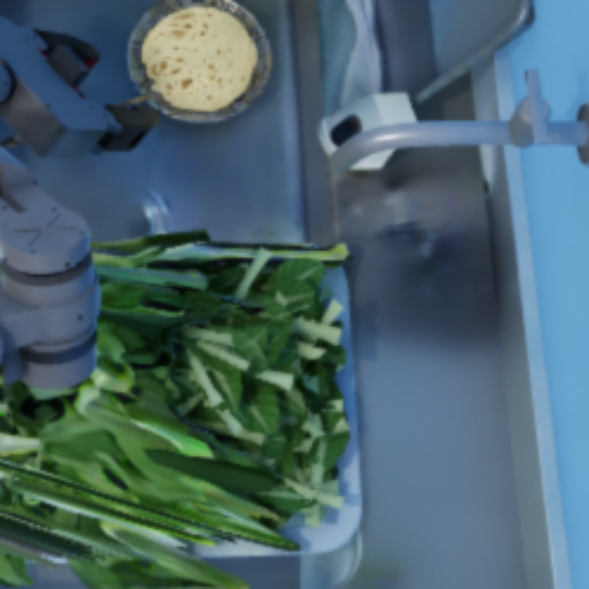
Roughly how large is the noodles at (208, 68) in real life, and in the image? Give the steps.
True size ≈ 13.5 cm
Edges: (160, 21), (236, 96)
Apparent size = √((236 − 160)² + (96 − 21)²) = 107 px
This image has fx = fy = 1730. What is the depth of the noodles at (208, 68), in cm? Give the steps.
Distance from the camera = focal length × true size / apparent size = 1730 × 13.5 / 107 = 218.3 cm
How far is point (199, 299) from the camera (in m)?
1.68
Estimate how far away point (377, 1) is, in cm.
197.8
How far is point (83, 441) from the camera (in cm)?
167.1
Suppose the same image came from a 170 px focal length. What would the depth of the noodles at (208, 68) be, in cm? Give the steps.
Distance from the camera = focal length × true size / apparent size = 170 × 13.5 / 107 = 21.4 cm
